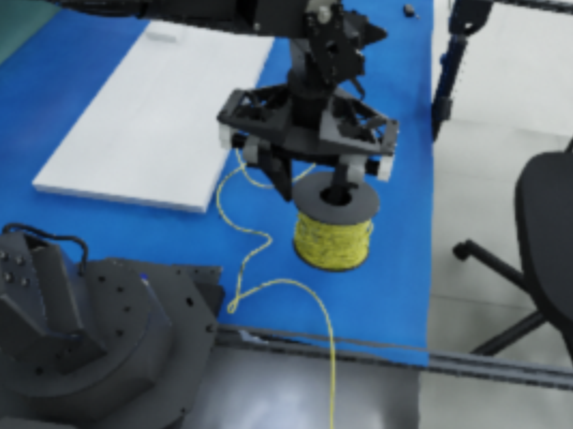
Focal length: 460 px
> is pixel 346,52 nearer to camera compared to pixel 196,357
yes
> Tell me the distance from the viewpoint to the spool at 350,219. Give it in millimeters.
442
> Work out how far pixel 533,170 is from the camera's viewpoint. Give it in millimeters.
980
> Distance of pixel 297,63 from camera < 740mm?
yes
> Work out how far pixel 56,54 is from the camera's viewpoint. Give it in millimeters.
854
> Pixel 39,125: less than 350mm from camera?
no
